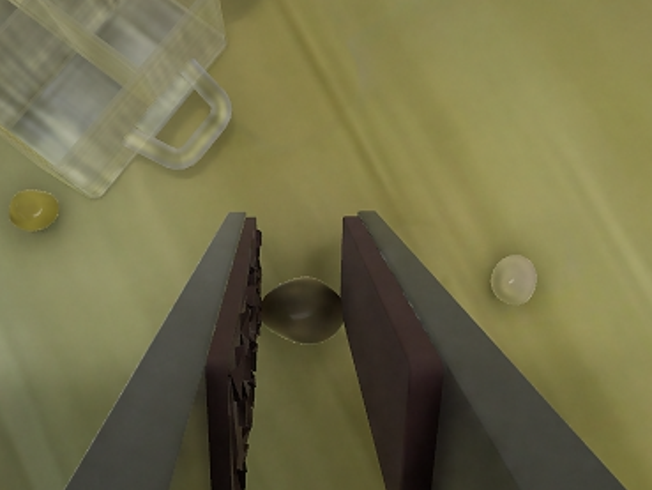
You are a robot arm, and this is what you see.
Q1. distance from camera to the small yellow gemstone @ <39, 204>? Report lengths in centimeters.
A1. 13.1

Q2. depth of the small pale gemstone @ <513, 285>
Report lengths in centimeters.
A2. 13.9

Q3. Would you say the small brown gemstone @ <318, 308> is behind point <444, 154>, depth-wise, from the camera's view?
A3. No

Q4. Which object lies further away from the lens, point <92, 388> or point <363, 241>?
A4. point <92, 388>

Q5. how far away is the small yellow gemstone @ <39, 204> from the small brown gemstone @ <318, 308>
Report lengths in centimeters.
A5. 8.7

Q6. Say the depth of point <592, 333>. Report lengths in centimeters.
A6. 14.6

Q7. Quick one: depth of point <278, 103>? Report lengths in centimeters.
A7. 14.8

